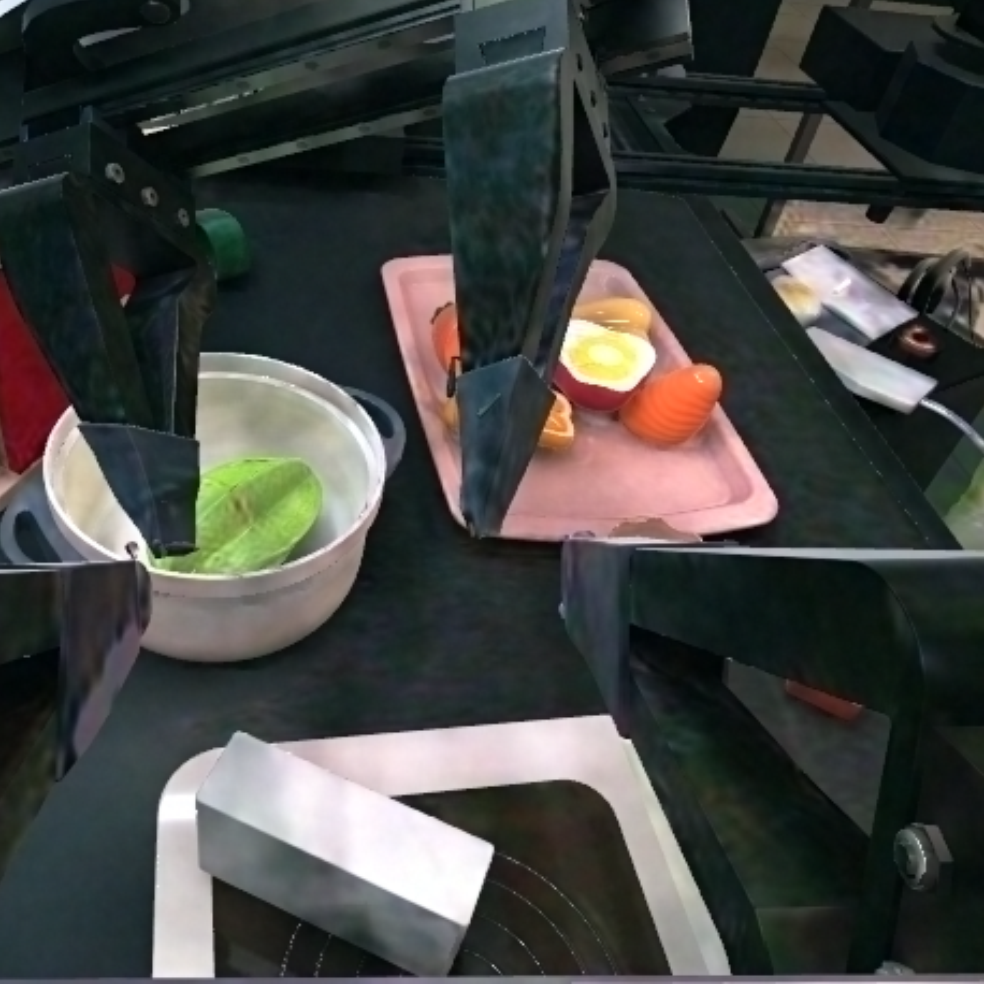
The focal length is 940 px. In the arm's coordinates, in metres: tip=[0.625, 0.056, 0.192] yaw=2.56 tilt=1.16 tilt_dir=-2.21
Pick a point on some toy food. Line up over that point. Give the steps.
Toy food: pixel (609, 368)
Going straight down, the gripper lands at: (305, 938)
Gap right in the image ≈ 0.128 m
Gap up in the image ≈ 0.266 m
Image right, in the arm's axes = (cos(yaw), sin(yaw)) = (cos(2.56), sin(2.56)) = (-0.836, 0.549)
Image up, in the arm's axes = (-sin(yaw), cos(yaw)) = (-0.549, -0.836)
Move = gap right × image right + gap up × image up = 0.128 × (-0.836, 0.549) + 0.266 × (-0.549, -0.836) = (-0.253, -0.152) m
Goal = tip + move = (0.625, 0.056) + (-0.253, -0.152) = (0.372, -0.096) m
Length of the move = √((-0.253)² + (-0.152)²) = 0.295 m
Lined up to begin with (within 0.02 m)? 0.295 ≥ 0.02, so no
